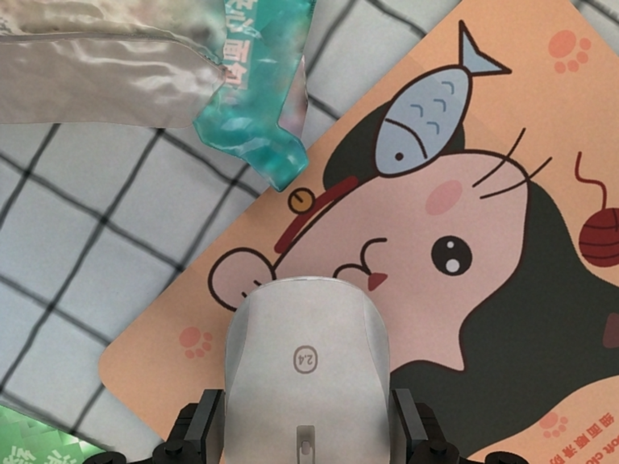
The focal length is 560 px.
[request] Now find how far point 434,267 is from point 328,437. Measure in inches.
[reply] Approximately 3.7 inches
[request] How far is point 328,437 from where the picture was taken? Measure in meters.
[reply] Approximately 0.183 meters
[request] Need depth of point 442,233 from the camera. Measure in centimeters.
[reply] Approximately 24.1 centimeters
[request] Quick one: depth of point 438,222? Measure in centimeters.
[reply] Approximately 24.0 centimeters
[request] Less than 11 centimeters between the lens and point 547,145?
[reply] No
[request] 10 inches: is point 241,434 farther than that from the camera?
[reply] No
